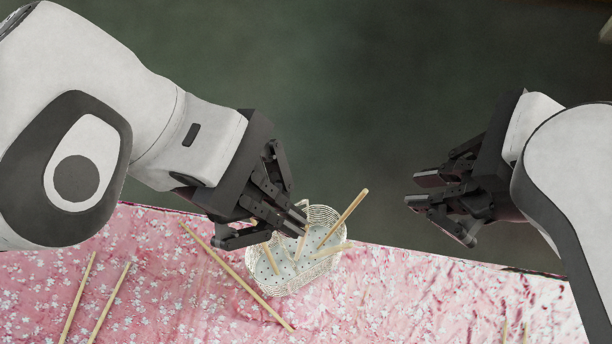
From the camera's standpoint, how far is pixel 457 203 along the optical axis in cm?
59.0

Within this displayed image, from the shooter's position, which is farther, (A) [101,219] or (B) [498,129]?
(B) [498,129]

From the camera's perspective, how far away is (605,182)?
31.1 cm

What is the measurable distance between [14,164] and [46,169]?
0.064 ft

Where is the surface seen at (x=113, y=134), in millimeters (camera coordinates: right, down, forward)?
(-139, -27, 413)

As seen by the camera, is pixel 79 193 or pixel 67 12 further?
pixel 67 12

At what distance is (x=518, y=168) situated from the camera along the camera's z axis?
36.7 cm

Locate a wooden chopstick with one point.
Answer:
[109, 304]

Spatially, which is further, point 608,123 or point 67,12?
point 67,12

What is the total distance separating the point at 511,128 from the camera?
0.46m

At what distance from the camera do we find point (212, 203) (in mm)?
458

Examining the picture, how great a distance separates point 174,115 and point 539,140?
0.909 ft

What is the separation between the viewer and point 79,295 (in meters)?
0.92

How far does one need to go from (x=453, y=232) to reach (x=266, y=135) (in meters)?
0.21

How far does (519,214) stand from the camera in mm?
517

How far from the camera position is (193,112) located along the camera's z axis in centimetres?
47.2

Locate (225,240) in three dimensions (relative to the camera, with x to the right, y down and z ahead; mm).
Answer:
(-77, 66, 552)
